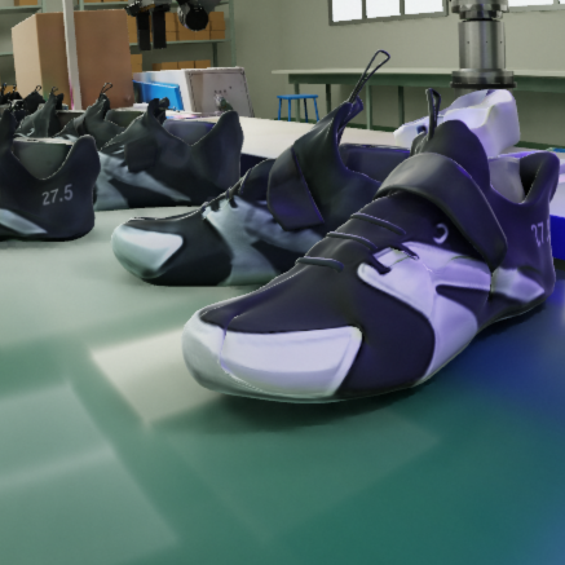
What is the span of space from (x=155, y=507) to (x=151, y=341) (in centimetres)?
13.4

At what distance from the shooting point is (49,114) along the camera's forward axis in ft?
2.803

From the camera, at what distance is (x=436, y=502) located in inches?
7.61

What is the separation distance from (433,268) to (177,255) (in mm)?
181

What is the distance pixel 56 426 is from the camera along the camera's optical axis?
0.240 m

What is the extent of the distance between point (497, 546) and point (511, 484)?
32 mm

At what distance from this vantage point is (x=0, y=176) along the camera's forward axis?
46.3 centimetres

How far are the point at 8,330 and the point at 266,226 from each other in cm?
17.5

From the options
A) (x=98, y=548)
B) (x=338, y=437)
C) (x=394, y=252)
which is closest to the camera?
(x=98, y=548)

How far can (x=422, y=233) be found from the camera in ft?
0.891

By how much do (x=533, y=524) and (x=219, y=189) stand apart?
1.580ft

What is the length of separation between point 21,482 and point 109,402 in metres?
0.065

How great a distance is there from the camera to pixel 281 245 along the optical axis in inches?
14.96

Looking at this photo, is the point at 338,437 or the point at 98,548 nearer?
the point at 98,548

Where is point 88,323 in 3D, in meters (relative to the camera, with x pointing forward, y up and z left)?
(0.338, -0.027, 0.115)

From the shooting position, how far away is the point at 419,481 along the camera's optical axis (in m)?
0.205

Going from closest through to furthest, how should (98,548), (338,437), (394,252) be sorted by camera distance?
(98,548), (338,437), (394,252)

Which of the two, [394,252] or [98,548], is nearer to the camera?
[98,548]

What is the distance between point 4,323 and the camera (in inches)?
13.17

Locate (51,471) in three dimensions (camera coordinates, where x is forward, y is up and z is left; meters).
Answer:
(0.211, -0.077, 0.088)

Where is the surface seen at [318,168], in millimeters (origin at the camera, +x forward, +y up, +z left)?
(369, 72, -23)

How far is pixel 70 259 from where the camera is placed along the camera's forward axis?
0.450 metres
